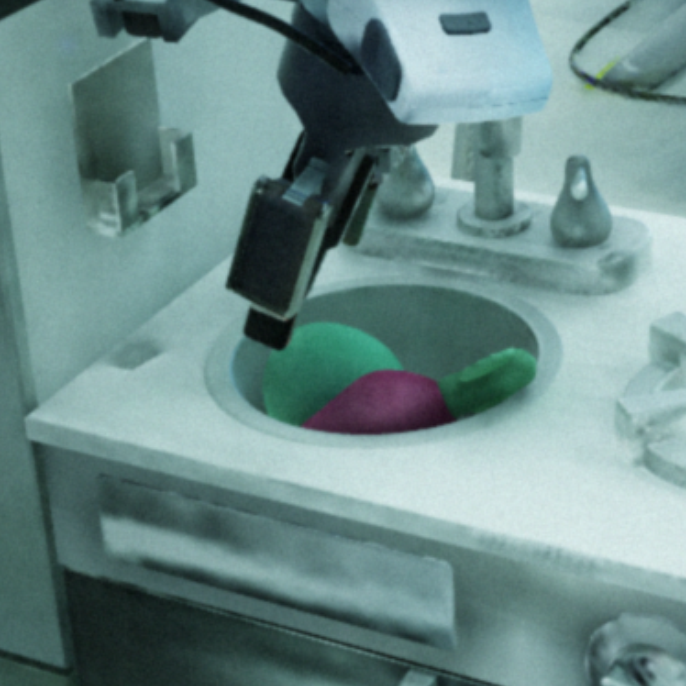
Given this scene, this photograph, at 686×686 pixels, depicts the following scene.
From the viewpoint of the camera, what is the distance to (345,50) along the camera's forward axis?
38.01 inches

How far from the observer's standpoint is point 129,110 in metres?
1.089

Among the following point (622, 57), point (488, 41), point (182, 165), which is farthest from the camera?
point (622, 57)

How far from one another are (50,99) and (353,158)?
143mm

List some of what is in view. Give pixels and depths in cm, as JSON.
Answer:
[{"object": "toy tap knob", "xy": [575, 217], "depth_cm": 113.8}, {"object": "toy oven knob", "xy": [652, 672], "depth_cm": 94.7}]

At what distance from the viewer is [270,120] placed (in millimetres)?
1218

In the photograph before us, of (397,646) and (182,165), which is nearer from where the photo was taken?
(397,646)

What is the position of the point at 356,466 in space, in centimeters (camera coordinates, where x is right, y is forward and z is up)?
(0.6, 101.1, -5.3)

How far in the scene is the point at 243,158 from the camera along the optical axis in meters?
1.201

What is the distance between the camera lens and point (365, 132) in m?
0.986

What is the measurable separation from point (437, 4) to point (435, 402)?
0.652 ft

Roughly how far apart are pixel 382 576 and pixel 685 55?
1649mm

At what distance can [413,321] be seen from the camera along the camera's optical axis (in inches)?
45.68

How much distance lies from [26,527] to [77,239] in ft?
0.451

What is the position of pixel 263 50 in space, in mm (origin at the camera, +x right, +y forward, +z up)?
(-40, 1198, 147)

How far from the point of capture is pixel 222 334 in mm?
1125

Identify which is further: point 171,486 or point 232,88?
point 232,88

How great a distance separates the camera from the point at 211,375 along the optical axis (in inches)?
42.89
